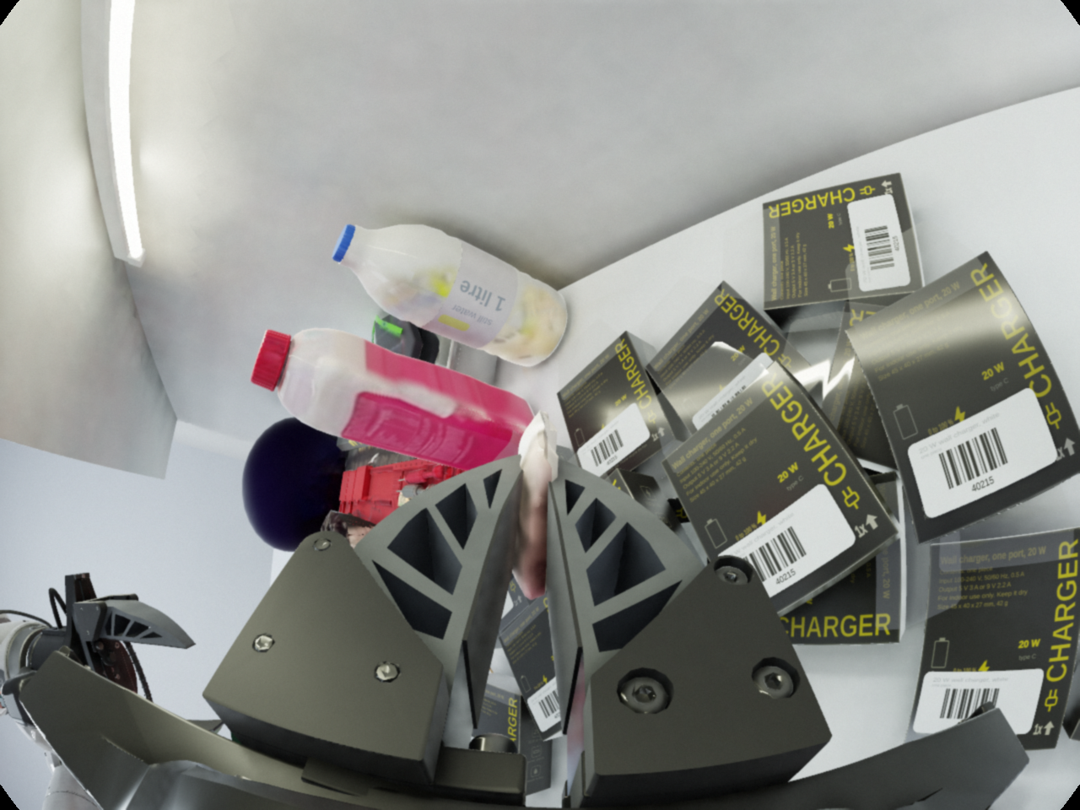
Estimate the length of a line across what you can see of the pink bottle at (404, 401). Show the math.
Physical span: about 7.5 cm
Edge pixels: (387, 450), (419, 359)
Apparent span = sqrt((419 - 387)^2 + (450 - 359)^2) = 96 px
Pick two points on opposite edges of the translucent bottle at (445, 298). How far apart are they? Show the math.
Physical span: about 7.7 cm
Edge pixels: (432, 332), (468, 243)
Apparent span = sqrt((468 - 432)^2 + (332 - 243)^2) = 96 px
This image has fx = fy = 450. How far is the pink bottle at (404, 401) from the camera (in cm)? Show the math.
Distance = focal length * physical span / apparent span = 450 * 7.5 / 96 = 35.2 cm
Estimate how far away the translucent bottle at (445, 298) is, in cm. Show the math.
Distance = focal length * physical span / apparent span = 450 * 7.7 / 96 = 36.1 cm
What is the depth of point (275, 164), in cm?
27.1
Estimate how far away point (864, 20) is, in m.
0.130
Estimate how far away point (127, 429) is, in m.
0.603
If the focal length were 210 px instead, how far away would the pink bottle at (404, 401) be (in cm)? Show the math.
Distance = focal length * physical span / apparent span = 210 * 7.5 / 96 = 16.4 cm
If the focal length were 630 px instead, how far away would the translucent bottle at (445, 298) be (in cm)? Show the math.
Distance = focal length * physical span / apparent span = 630 * 7.7 / 96 = 50.5 cm
